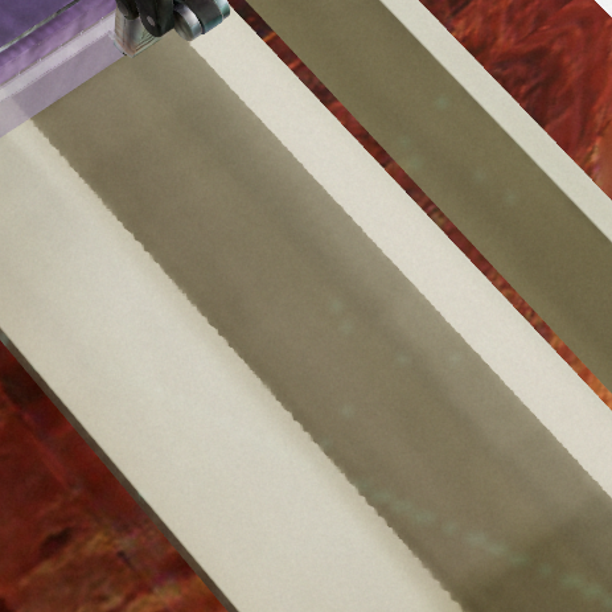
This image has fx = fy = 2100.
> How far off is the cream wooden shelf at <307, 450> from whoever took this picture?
I'd say 79.7 cm.
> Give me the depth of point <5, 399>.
That's 107.6 cm.
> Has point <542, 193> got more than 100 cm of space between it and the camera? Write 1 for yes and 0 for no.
0
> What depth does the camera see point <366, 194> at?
84.6 cm from the camera.
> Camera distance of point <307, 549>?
Roughly 78.1 cm.
